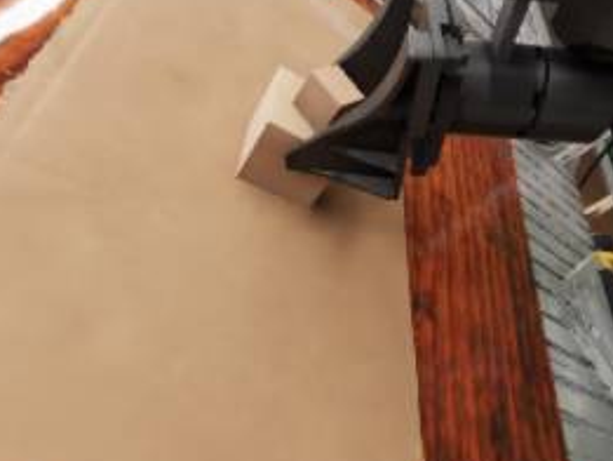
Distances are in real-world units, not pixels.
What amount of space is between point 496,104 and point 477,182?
301 millimetres

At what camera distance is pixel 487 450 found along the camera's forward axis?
290mm

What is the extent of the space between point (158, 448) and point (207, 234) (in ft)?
0.41

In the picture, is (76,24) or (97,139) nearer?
(97,139)

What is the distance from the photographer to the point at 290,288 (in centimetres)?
27.7

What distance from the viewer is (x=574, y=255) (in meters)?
0.56

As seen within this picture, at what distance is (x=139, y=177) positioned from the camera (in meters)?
0.27

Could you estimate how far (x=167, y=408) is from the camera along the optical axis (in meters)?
0.20

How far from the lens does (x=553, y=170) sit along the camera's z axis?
0.69m

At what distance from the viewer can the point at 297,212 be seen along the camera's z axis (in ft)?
1.04

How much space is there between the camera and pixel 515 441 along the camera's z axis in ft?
1.01

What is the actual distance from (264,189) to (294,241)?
0.149 feet

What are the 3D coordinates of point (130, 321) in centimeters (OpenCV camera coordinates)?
(-8.8, 4.9, 21.9)

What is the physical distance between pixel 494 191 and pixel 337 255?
0.32 metres

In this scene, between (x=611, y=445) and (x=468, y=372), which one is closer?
(x=468, y=372)

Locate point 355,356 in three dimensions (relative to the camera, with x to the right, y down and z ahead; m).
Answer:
(0.036, 0.089, 0.270)

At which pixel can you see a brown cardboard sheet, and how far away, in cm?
[116, 344], 21.0 cm

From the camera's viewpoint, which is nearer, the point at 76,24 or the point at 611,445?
the point at 76,24
